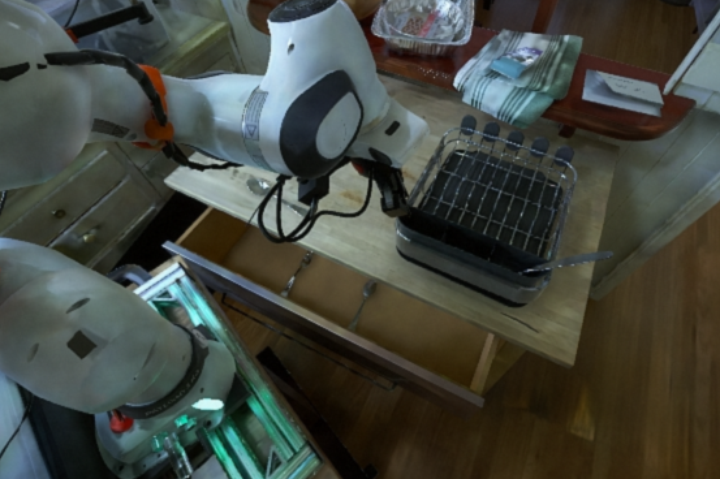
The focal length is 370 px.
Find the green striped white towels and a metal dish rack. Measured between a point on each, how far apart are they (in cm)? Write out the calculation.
Green striped white towels: at (522, 109), depth ≈ 93.5 cm
Metal dish rack: at (539, 145), depth ≈ 89.5 cm
Gap across the image ≈ 9.8 cm
Depth gap = 93.5 - 89.5 = 4.0 cm
Distance = √(gap across the image² + depth gap²) = √(9.8² + 4.0²) = 10.6 cm
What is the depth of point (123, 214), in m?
1.324
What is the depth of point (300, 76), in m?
0.334
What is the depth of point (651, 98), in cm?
93.5
